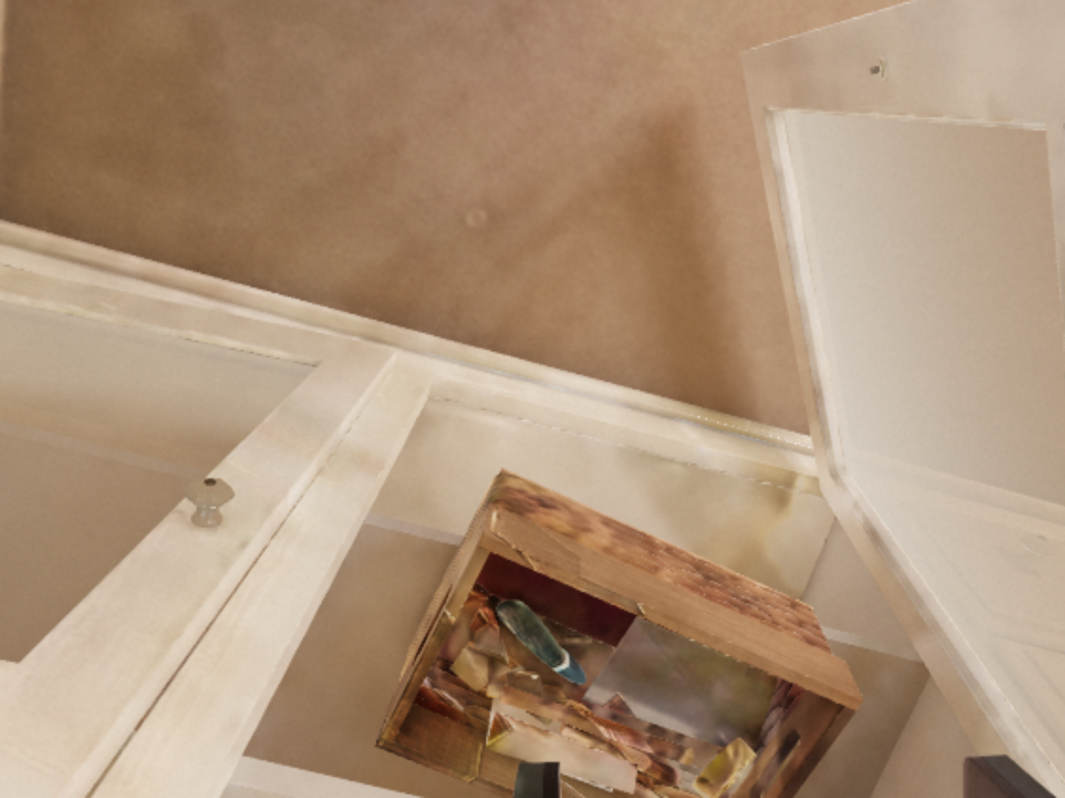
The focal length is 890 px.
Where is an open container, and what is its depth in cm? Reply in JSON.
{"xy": [689, 702], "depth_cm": 69.5}
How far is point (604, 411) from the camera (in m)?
1.049
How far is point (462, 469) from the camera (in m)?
1.037
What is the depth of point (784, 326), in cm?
106.1
